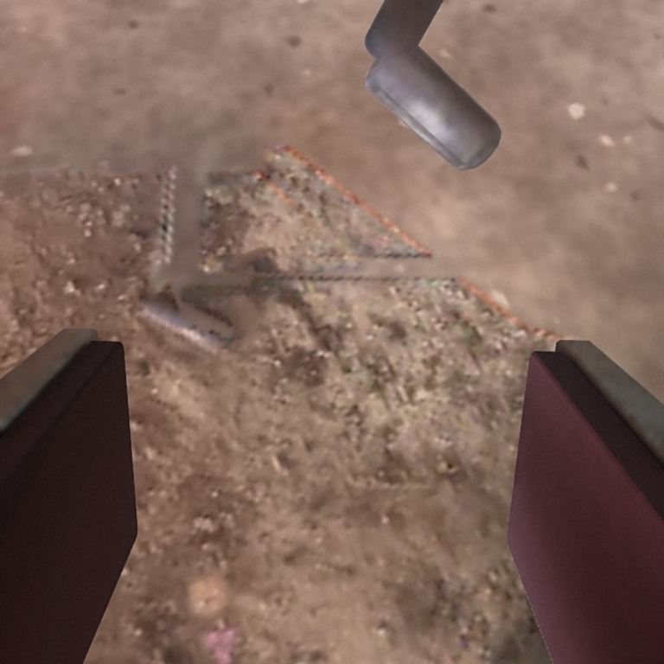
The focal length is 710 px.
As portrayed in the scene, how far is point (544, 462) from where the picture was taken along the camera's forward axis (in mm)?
66

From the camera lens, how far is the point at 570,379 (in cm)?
6.4

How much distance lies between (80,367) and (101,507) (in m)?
0.013

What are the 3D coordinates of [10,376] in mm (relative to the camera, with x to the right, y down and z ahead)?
(-27, 4, 60)

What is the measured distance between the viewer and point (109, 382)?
6.7 cm

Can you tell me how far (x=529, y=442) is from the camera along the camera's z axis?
0.071 metres

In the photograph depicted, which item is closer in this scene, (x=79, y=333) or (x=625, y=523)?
(x=625, y=523)

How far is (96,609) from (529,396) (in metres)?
0.046

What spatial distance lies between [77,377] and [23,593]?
1.9cm

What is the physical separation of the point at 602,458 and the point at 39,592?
0.139ft

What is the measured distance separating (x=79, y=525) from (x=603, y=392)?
0.046 m

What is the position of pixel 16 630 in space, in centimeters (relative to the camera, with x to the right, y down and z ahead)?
(-2.1, 2.0, 4.8)

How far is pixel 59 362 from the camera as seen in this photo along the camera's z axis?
0.207 feet

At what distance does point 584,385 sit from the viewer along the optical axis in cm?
6.3

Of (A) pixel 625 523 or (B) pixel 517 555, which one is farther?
(B) pixel 517 555

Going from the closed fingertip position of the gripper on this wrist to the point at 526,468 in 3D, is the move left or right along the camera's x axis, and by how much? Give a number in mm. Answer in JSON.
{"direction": "right", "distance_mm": 21}

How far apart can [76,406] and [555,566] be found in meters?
0.043

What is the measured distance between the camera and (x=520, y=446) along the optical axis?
75mm

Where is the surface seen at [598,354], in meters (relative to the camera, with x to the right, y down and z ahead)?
(0.026, 0.002, 0.069)

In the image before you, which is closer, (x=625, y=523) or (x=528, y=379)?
(x=625, y=523)

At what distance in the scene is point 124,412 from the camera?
0.236ft

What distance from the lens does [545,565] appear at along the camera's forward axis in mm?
65

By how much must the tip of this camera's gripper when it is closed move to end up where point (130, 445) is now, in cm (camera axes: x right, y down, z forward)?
(-2.1, 0.0, -0.1)

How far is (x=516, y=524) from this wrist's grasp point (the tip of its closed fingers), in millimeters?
22
